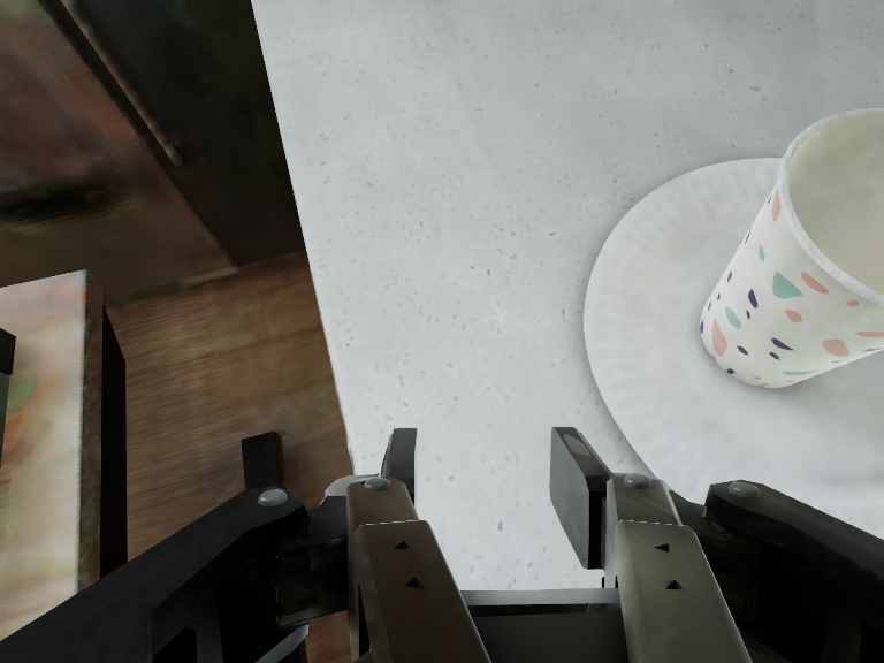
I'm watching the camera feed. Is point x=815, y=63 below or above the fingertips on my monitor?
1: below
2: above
2: above
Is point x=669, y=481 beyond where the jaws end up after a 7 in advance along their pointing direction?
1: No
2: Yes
1: No
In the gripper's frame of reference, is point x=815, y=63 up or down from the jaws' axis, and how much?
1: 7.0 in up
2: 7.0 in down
1: 7.0 in up
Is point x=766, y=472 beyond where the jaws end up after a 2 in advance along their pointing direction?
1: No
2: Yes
2: Yes
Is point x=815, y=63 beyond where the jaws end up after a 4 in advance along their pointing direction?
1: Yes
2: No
1: Yes
